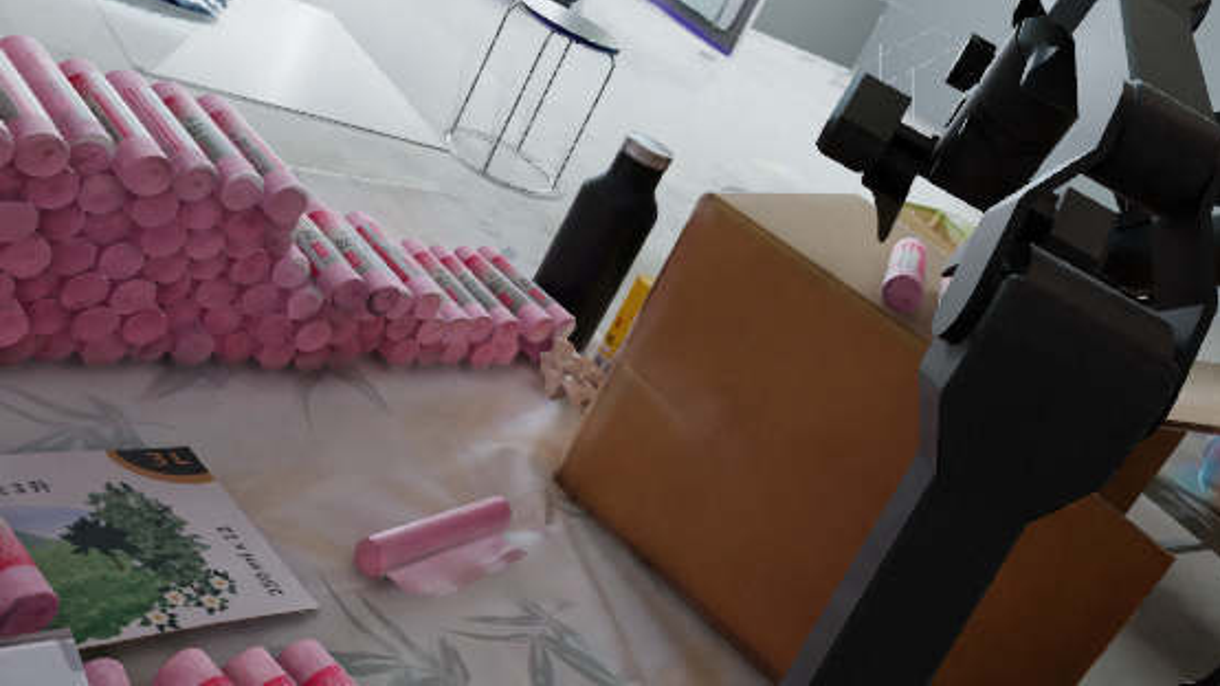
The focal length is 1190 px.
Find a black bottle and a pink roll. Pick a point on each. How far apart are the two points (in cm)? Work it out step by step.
Black bottle: at (596, 271), depth ≈ 109.4 cm
Pink roll: at (456, 537), depth ≈ 76.0 cm
Difference in the image plane ≈ 18.5 cm
Depth difference = 109.4 - 76.0 = 33.4 cm
Distance = √(difference in the image plane² + depth difference²) = √(18.5² + 33.4²) = 38.2 cm
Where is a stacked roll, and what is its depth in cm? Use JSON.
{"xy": [38, 185], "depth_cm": 65.3}
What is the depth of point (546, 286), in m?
1.11
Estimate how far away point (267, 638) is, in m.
0.63
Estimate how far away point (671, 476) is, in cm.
85.8
